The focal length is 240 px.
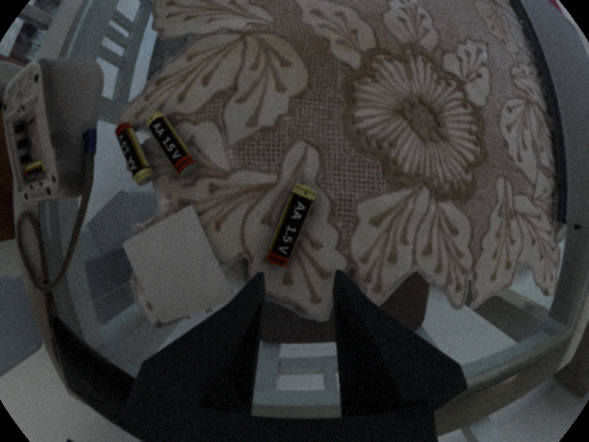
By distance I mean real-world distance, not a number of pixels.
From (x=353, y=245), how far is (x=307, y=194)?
4.6 cm

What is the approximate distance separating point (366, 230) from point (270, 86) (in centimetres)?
11.3

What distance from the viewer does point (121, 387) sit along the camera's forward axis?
6.15 inches

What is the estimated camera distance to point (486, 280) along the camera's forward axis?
0.152m

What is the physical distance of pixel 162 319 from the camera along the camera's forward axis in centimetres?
15.4

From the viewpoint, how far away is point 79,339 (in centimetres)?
16.2

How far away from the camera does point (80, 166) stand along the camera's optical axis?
130mm

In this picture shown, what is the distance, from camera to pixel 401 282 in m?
0.152

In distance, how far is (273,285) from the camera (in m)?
0.152

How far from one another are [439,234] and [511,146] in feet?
0.376

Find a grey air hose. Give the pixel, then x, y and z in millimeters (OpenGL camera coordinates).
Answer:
[90,158], at (-157, 48, -131)

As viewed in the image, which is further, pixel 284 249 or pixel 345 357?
pixel 284 249

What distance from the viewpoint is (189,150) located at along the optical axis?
143mm

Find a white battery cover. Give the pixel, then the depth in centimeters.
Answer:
[192, 265], 14.9 centimeters

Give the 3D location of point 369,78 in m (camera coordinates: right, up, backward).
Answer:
(0.051, 0.097, -0.136)

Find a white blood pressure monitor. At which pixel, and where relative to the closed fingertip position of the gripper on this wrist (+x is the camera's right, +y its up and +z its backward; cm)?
(57, 128), offset (-17.4, 9.7, 1.5)

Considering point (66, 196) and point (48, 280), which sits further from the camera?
point (48, 280)

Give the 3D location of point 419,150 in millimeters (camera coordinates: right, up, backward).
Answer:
(85, 48, -141)

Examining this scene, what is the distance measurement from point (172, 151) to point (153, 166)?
0.092 ft
